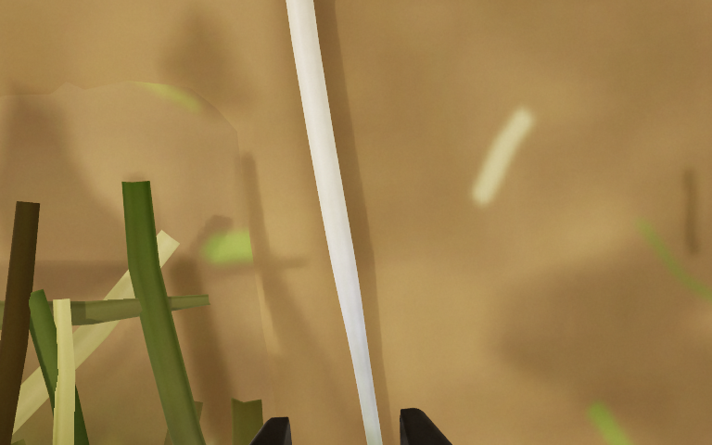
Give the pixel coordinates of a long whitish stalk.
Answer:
(324,140)

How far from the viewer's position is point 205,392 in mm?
148

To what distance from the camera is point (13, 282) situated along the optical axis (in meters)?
0.128

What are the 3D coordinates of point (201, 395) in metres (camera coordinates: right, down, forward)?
(-0.030, 0.033, 0.148)

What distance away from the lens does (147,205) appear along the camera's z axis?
0.424 feet

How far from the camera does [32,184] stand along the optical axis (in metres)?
0.143

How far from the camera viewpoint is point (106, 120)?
142 millimetres

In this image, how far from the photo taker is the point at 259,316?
0.153 metres

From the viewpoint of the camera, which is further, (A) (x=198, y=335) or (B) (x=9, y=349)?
(A) (x=198, y=335)

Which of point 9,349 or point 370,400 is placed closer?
point 9,349

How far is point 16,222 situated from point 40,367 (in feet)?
0.085

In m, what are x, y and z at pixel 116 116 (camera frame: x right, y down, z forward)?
(-0.044, -0.020, 0.142)

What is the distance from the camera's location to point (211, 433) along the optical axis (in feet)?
0.487

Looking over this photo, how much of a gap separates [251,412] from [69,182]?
2.15 inches

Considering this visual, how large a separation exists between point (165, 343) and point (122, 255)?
0.023 m

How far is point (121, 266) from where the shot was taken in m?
0.146

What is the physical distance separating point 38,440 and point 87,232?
0.126 feet
